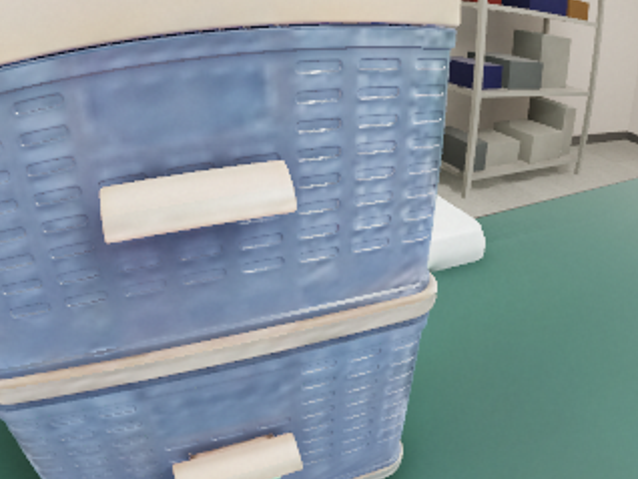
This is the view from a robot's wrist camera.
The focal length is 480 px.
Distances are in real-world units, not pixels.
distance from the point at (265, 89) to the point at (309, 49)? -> 1.2 centimetres
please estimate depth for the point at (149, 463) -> 12.0 centimetres
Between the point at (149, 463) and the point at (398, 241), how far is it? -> 9.2 centimetres
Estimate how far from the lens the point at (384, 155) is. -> 10.5 centimetres
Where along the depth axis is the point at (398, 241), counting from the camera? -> 11.8 centimetres
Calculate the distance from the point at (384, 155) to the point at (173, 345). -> 6.5 centimetres
